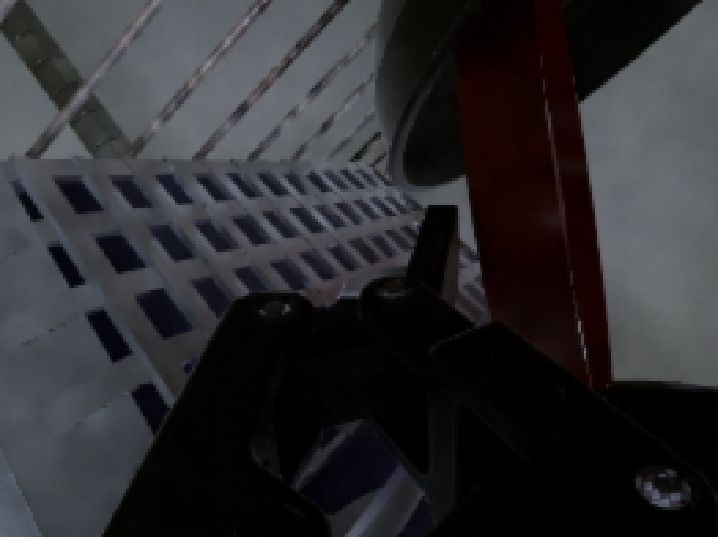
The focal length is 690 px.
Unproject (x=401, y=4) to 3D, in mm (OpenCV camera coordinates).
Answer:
(12, -66, 165)

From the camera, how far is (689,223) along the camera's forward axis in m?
0.51

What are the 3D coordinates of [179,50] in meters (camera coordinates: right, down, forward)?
(-0.155, -0.205, 0.655)

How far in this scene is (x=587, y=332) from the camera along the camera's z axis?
265mm

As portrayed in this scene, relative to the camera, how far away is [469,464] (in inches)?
4.02

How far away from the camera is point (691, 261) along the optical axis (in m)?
0.51

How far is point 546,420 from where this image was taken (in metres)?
0.08

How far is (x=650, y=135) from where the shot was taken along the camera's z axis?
511 mm

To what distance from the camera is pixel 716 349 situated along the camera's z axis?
0.51m

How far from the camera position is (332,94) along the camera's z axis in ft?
1.99

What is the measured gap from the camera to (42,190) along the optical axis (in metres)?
0.16
